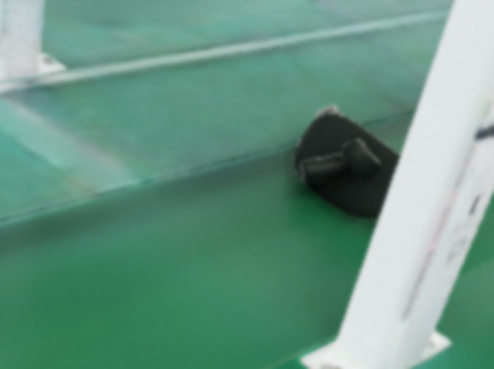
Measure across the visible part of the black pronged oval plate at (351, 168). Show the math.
Real size ≈ 6.7 cm
Opposite edges: (323, 198), (371, 133)
Size in pixels = √((371 - 323)² + (198 - 133)²) = 81 px
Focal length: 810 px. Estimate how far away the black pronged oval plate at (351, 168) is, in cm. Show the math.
Depth = focal length · real size / size in pixels = 810 · 6.7 / 81 = 67.0 cm
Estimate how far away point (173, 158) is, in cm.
71.2
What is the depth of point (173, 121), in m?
0.78
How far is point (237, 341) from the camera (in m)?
0.52
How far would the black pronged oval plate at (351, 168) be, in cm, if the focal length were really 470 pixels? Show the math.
Depth = focal length · real size / size in pixels = 470 · 6.7 / 81 = 38.9 cm
